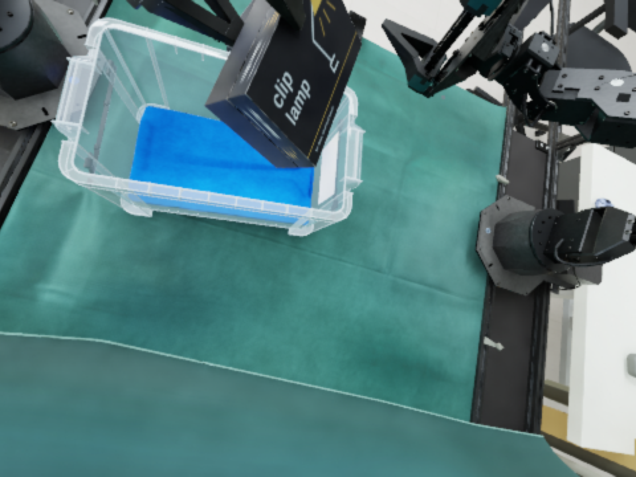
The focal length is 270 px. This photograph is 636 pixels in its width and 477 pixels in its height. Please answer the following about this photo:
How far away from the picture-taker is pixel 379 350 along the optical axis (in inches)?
20.04

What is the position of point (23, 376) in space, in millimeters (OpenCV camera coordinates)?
(-348, 163, 307)

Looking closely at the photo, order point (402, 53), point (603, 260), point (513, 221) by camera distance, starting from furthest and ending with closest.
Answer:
point (513, 221) > point (603, 260) > point (402, 53)

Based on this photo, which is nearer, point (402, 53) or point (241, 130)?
point (241, 130)

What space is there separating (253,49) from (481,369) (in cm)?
65.1

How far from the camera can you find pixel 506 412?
58.3 centimetres

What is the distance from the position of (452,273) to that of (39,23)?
75.5cm

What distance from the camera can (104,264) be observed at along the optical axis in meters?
0.39

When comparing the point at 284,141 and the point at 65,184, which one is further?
the point at 65,184

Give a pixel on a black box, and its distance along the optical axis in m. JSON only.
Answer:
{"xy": [310, 65], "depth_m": 0.222}

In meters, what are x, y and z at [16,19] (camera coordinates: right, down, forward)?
(-0.354, -0.257, 0.305)

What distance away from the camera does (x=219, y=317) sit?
429mm

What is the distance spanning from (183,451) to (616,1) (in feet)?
5.73

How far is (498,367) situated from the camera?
0.59 m

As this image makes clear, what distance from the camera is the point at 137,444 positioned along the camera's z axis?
0.28 m

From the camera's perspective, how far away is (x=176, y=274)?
41.7 cm

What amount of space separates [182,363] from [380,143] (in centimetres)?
53.1

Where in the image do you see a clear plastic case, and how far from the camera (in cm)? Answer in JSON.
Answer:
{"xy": [168, 69], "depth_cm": 34.0}

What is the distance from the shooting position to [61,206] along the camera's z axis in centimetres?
37.9
